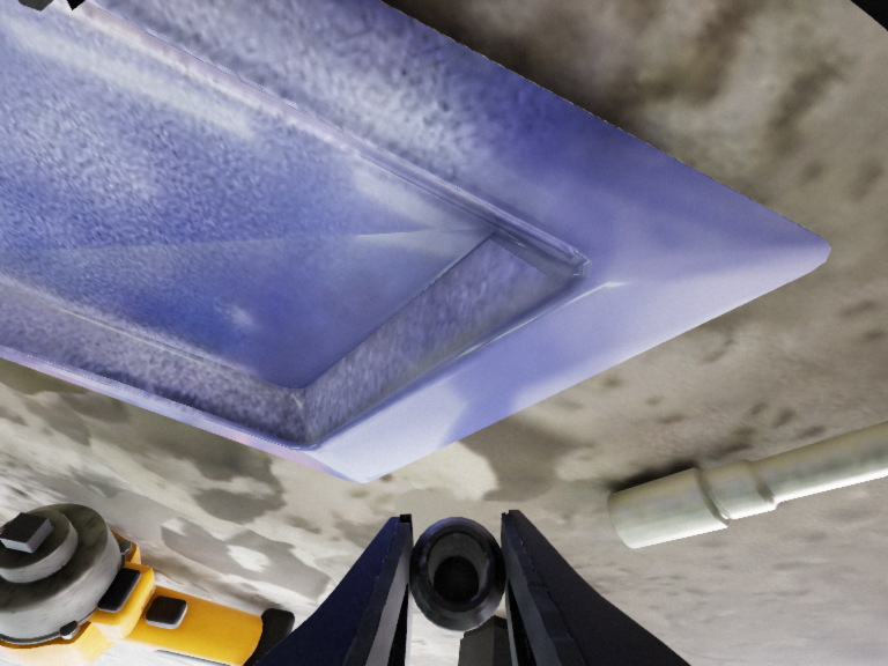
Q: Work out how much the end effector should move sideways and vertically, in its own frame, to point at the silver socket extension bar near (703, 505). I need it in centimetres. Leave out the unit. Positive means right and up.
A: (8.7, -2.1)
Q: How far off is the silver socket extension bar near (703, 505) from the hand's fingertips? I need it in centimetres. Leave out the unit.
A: 9.6
